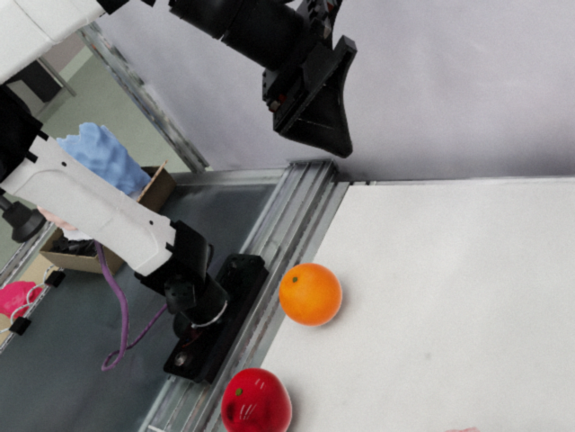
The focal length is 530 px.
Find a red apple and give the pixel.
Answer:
(260, 393)

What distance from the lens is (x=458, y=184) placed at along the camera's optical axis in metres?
0.724

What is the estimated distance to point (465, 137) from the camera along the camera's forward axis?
29.67 inches

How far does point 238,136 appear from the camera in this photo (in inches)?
38.46

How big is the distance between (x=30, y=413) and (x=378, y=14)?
30.92 inches

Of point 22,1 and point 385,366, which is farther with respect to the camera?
point 385,366

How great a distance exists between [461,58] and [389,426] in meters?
0.437

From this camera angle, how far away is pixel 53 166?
0.560m

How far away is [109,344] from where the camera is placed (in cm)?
86.4

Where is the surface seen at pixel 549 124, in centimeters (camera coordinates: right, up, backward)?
(33.3, 11.6, -68.0)

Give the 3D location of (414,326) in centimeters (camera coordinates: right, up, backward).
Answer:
(14.6, -12.6, -61.4)

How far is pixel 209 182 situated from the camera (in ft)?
3.431

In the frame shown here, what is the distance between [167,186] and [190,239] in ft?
1.428

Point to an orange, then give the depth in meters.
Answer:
(320, 292), 0.635 meters

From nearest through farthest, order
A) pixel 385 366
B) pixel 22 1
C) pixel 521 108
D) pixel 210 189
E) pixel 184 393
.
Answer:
1. pixel 22 1
2. pixel 385 366
3. pixel 521 108
4. pixel 184 393
5. pixel 210 189

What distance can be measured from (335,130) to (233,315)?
34.1cm

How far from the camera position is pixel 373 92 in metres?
0.759

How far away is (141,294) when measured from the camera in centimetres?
91.0

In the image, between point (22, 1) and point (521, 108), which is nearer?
point (22, 1)
